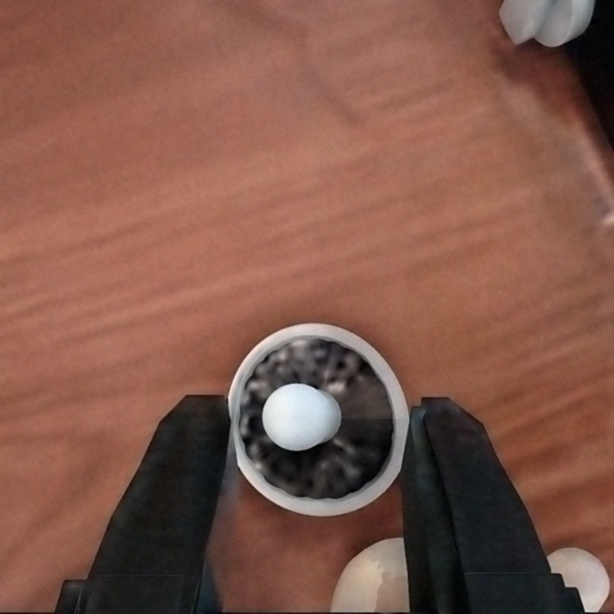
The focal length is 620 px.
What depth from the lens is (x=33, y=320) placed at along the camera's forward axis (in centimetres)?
17.6

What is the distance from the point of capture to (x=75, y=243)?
0.582ft

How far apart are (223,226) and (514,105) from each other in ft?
0.29

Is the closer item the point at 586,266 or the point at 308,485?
the point at 308,485

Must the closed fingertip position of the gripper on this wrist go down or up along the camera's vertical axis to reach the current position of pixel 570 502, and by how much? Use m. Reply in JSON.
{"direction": "down", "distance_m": 0.028}

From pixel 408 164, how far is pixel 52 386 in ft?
0.39

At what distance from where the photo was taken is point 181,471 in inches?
4.05

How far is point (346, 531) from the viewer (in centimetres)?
16.8

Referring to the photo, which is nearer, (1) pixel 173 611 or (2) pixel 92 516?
(1) pixel 173 611

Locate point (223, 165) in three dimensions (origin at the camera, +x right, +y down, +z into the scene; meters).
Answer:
(-0.024, -0.041, 0.178)

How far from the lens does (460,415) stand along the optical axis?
11.2 cm

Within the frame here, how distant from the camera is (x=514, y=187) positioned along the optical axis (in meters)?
0.17

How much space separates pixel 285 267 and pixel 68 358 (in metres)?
0.07

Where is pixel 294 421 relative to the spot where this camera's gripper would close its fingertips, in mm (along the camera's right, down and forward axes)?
(-5, 0, 3)

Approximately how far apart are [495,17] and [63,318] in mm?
151

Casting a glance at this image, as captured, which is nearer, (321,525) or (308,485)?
(308,485)

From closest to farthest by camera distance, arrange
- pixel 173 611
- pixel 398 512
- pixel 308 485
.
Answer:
pixel 173 611 < pixel 308 485 < pixel 398 512

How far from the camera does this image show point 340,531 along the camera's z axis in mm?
168

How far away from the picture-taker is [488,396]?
170 mm

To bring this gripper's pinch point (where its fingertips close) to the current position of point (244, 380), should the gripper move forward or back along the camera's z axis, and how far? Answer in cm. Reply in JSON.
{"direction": "forward", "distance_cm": 2.7}

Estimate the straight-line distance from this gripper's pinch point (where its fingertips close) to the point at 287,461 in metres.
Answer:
0.03

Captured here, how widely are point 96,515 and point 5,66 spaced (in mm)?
132

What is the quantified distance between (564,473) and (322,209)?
97 millimetres

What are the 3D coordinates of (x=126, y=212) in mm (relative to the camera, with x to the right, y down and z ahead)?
(-51, -27, 178)

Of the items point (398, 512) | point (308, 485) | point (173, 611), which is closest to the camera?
point (173, 611)

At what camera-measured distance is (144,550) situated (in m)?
0.09

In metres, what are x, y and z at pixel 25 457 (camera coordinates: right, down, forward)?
(-0.078, 0.042, 0.172)
